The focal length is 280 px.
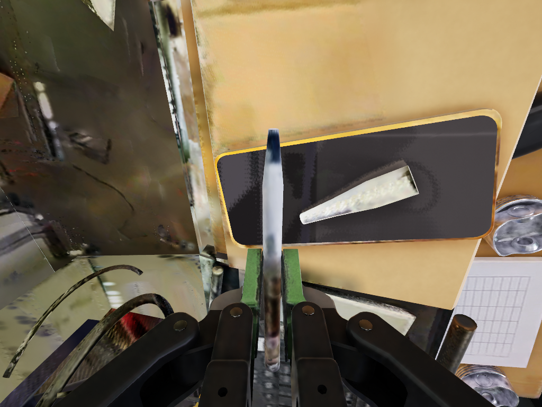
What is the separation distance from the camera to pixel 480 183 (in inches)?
6.46

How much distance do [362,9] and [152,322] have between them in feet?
1.285

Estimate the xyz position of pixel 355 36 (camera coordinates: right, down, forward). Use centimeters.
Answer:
(4.9, -9.6, 16.0)

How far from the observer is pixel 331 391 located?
7.0cm

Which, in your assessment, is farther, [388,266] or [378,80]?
[388,266]

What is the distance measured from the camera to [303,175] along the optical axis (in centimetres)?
19.0

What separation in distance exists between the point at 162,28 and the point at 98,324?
35.6cm

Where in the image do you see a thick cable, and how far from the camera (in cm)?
(86, 348), 28.7 cm

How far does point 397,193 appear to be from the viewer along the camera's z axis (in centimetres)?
16.0

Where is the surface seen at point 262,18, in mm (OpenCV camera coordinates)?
(-5, -113, 169)

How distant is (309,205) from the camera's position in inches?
7.73

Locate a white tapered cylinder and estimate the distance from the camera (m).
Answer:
[373, 194], 0.165 m

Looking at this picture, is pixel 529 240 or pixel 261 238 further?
pixel 529 240

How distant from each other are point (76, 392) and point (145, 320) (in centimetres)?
32.6

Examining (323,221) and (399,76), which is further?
(323,221)

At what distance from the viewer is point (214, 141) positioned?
206 millimetres

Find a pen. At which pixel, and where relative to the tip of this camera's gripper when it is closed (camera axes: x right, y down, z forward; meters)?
[269, 229], offset (-0.001, -0.022, -0.020)

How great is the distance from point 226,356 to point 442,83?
6.89 inches

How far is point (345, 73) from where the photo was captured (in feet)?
0.550

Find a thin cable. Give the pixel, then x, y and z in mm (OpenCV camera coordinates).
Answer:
(133, 268), at (-195, 92, 390)

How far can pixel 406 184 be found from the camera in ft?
0.513
